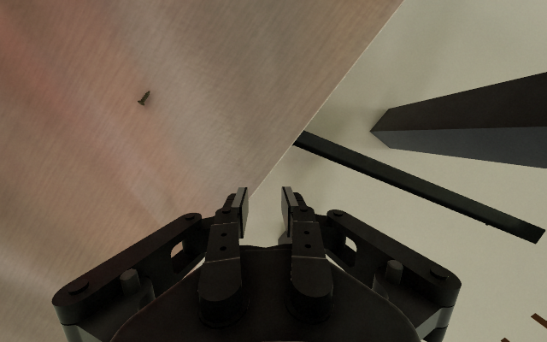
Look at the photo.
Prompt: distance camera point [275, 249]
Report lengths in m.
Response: 0.084 m

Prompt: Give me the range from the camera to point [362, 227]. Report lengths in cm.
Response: 9.7 cm

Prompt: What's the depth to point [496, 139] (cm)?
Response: 44.8 cm

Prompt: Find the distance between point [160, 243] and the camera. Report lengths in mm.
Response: 85 mm

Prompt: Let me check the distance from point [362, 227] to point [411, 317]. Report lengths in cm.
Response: 3.9 cm

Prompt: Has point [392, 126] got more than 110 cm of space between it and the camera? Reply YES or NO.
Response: NO

